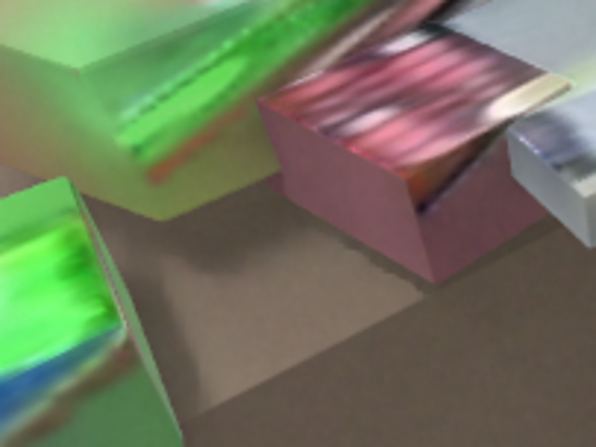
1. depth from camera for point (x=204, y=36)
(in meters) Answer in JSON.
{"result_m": 1.20}
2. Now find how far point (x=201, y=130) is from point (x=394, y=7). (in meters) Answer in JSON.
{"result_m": 0.21}
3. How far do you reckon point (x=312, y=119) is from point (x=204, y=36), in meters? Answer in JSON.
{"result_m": 0.12}
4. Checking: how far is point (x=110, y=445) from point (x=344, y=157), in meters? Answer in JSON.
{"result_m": 0.31}
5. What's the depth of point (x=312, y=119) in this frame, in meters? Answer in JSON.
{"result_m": 1.21}
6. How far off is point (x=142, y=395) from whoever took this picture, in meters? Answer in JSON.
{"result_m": 1.16}
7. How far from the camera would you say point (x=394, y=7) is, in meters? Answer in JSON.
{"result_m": 1.27}
